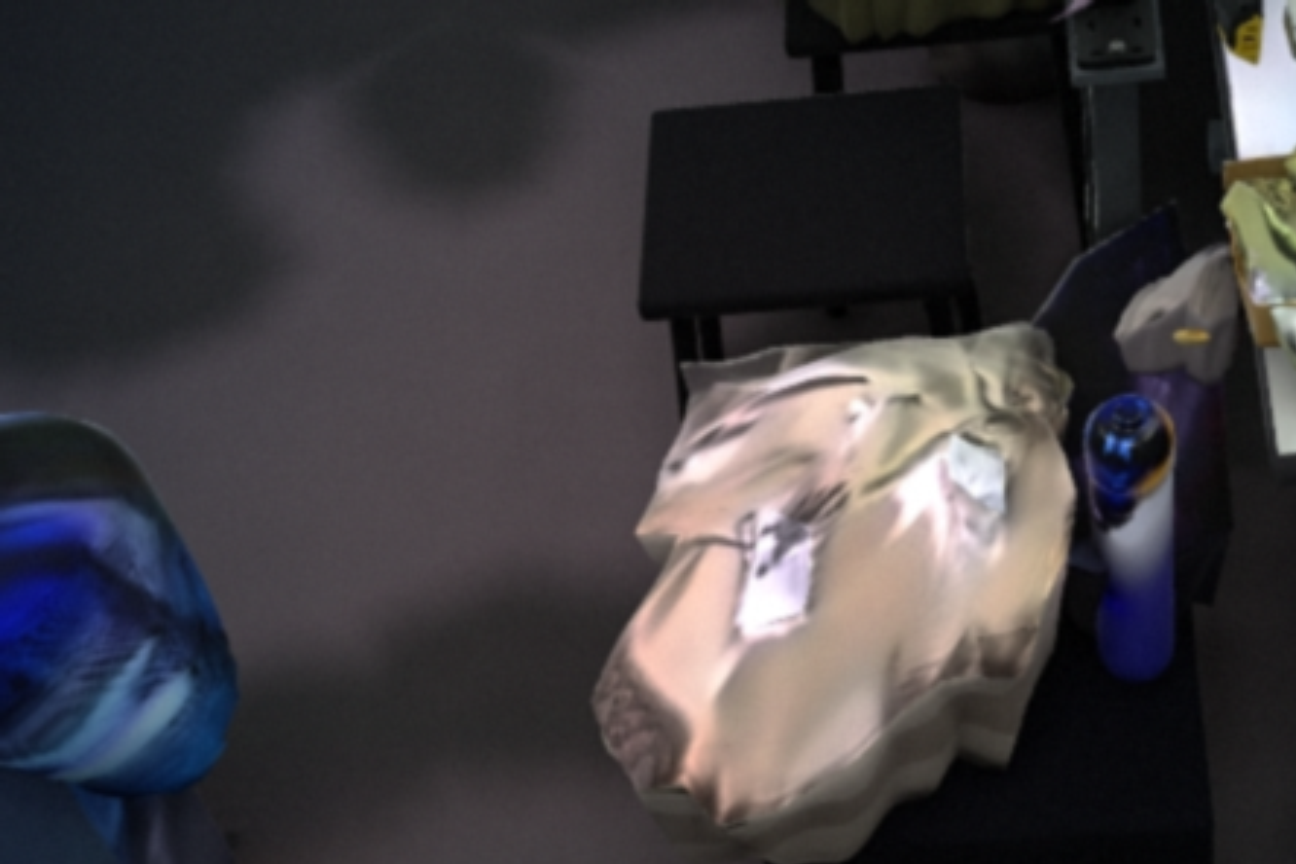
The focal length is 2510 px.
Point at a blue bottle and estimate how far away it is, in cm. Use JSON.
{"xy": [1131, 523], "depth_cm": 208.2}
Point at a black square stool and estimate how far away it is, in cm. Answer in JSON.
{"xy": [774, 237], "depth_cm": 258.6}
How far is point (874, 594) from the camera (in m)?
2.079
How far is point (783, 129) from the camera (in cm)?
268.5
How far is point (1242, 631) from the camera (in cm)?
270.3
